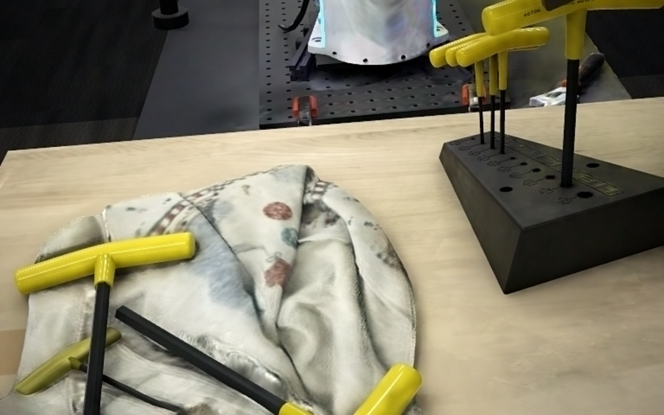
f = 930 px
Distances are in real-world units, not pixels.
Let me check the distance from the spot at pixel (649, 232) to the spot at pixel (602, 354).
125mm

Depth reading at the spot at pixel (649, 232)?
666mm

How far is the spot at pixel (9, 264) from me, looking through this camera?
707mm

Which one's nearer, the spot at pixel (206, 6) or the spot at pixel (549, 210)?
the spot at pixel (549, 210)

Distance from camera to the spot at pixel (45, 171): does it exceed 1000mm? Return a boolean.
false

